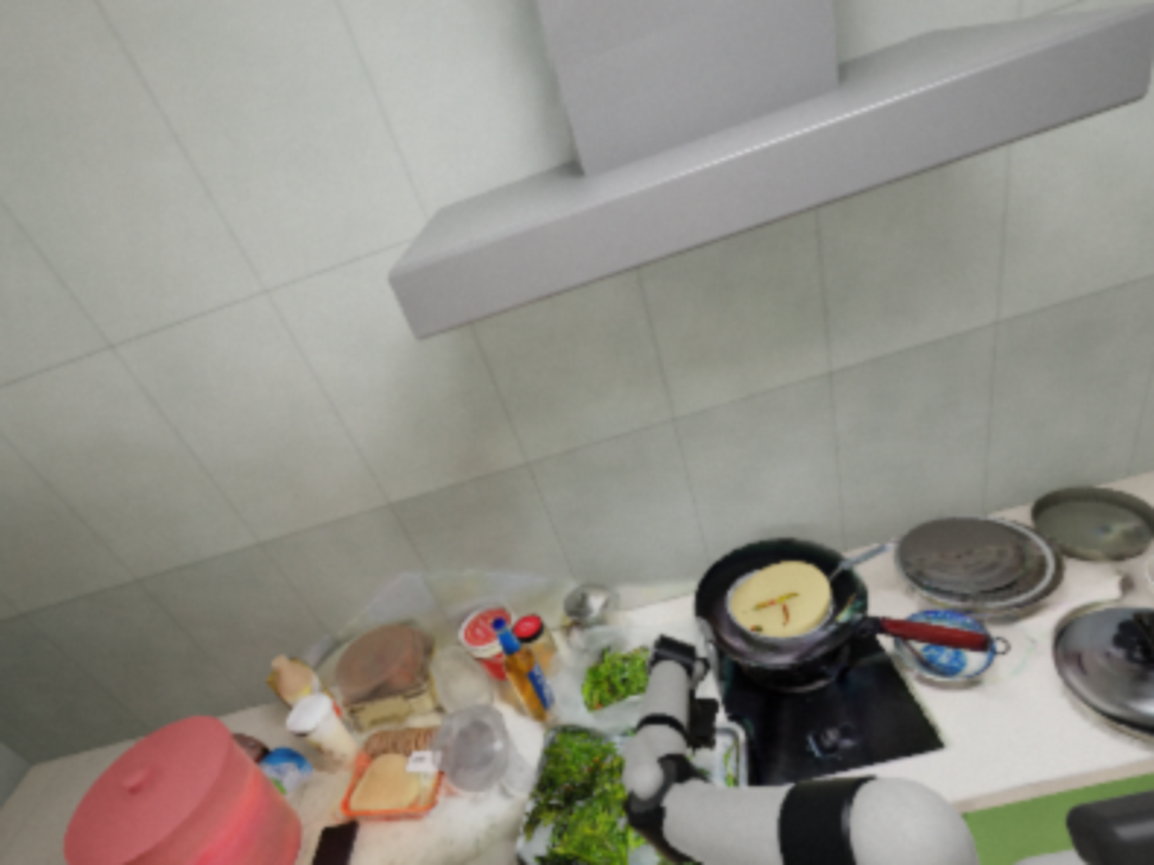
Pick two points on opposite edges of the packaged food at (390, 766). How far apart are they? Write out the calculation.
Actual span ≈ 17.1 cm
Opposite edges: (388, 730), (394, 812)
Span in pixels = √((394 - 388)² + (812 - 730)²) = 82 px
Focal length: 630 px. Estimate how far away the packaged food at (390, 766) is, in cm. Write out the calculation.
Distance from the camera = focal length · actual span / span in pixels = 630 · 17.1 / 82 = 131.4 cm
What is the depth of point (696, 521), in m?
1.363
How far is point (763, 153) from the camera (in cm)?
61.7
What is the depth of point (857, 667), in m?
1.188
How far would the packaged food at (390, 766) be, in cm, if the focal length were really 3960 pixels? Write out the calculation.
Distance from the camera = focal length · actual span / span in pixels = 3960 · 17.1 / 82 = 825.8 cm
